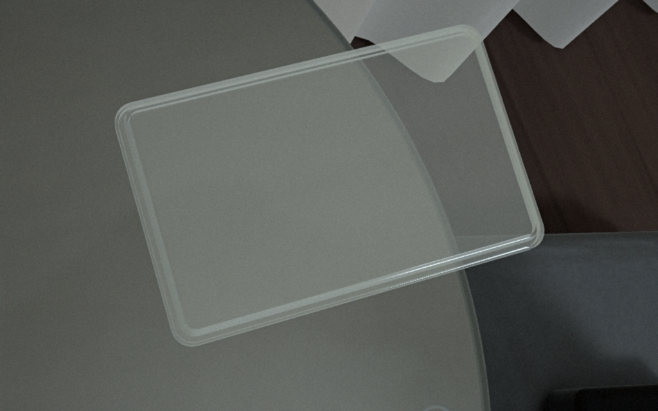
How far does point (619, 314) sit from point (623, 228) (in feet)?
0.799

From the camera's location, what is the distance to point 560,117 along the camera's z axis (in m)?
1.328

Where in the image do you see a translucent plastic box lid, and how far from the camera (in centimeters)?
(218, 186), 47.9 centimeters

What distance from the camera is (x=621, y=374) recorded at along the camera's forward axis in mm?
1082

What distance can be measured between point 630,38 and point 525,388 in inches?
20.37

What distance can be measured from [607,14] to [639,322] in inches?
17.42

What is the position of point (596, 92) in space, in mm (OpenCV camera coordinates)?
(322, -137, 1343)

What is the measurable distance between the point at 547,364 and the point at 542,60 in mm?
425

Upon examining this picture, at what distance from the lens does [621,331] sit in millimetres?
1091

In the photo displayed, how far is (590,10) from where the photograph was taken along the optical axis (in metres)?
1.192

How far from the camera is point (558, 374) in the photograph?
1071 millimetres

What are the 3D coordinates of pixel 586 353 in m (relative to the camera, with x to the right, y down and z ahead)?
(0.249, 0.143, 1.080)

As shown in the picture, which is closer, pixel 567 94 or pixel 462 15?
pixel 462 15

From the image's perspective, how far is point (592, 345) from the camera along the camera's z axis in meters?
1.083

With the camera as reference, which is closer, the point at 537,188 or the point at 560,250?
the point at 560,250

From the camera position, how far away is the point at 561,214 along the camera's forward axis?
4.281 feet

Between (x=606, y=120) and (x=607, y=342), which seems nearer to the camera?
(x=607, y=342)

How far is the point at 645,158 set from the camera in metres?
1.338
